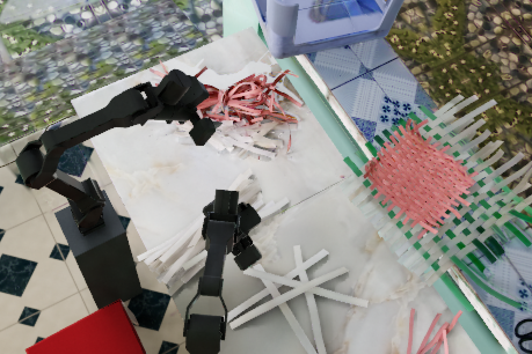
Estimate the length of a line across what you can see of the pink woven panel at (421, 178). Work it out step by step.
Real size ~ 27.6 cm
Edge pixels: (384, 143), (461, 215)
Size in the image = sqrt((461 - 384)**2 + (215 - 143)**2) = 105 px
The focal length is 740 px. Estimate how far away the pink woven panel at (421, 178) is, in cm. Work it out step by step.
Distance from the camera = focal length * real size / size in the image = 740 * 27.6 / 105 = 194.5 cm
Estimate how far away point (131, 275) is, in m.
2.19
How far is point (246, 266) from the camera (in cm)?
180.9
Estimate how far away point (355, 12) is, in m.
2.25
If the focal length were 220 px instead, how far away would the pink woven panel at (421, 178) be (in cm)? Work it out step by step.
Distance from the camera = focal length * real size / size in the image = 220 * 27.6 / 105 = 57.8 cm
